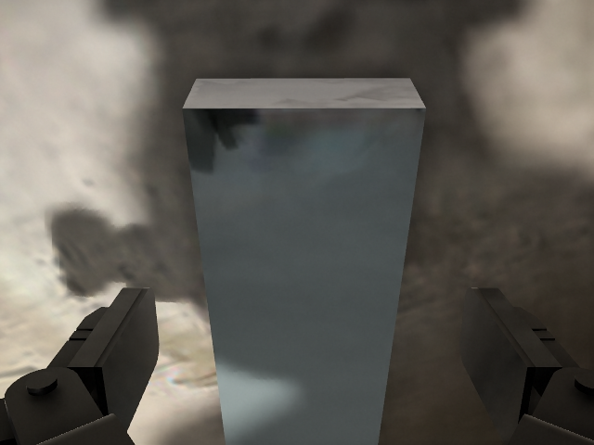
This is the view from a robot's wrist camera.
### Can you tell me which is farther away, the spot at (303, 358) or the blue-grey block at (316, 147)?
the spot at (303, 358)

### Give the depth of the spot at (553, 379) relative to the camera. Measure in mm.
95mm

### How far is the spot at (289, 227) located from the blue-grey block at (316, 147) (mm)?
22mm

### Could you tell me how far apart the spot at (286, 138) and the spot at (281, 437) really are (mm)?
107mm

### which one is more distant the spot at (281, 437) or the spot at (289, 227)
the spot at (281, 437)

